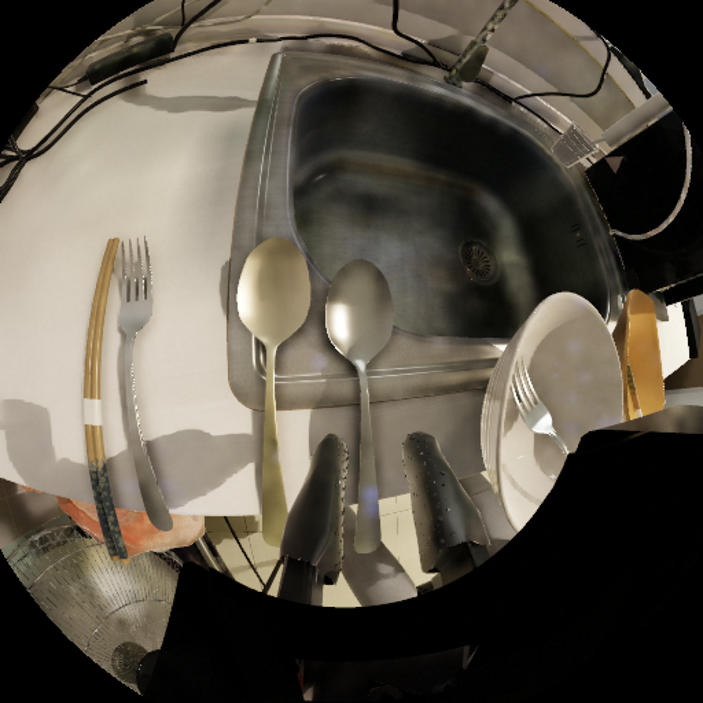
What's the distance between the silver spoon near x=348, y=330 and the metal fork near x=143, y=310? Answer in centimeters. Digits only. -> 13.4
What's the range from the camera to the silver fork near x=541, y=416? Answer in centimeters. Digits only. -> 17.5
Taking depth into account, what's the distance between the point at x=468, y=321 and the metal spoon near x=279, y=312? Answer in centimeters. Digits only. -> 36.9
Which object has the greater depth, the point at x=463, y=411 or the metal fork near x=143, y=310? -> point at x=463, y=411
